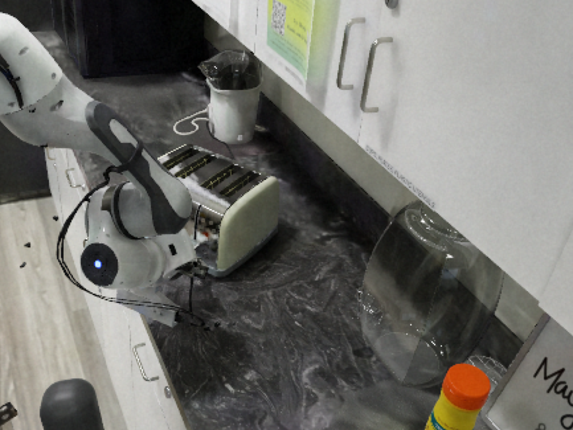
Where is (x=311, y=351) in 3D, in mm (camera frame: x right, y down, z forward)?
(50, 270, 1185)

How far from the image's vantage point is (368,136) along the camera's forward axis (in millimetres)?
903

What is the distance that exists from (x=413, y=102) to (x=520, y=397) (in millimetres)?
571

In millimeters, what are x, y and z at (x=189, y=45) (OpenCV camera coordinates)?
(-364, -638, 2275)

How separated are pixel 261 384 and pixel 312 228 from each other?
530 millimetres

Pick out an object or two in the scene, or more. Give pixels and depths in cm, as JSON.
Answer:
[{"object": "white popcorn popper", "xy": [233, 129], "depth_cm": 182.5}]

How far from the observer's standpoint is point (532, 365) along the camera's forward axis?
101.0cm

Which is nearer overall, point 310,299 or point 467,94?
point 467,94

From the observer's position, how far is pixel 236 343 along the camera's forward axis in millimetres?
1182

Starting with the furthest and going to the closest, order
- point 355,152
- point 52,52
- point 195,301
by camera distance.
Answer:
point 52,52 > point 355,152 > point 195,301

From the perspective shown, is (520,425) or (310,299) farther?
(310,299)

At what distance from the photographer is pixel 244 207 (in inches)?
51.16

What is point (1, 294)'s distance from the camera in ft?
7.82

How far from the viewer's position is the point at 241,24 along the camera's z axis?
1.25 m

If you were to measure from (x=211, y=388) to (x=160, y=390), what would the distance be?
0.22 m

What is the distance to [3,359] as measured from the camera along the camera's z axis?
2118mm

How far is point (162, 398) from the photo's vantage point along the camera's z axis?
1.26 metres

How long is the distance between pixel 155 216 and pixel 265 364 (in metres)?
0.38
